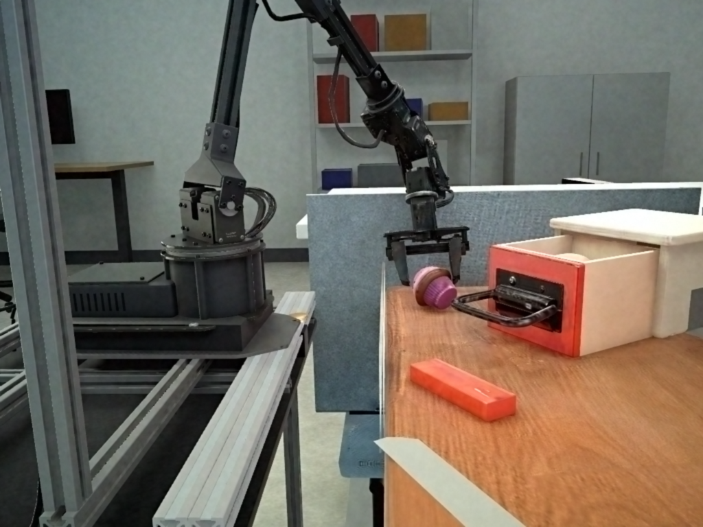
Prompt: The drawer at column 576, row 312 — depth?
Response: 54.8 cm

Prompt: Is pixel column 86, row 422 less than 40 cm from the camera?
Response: no

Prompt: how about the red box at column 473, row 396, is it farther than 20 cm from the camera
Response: yes

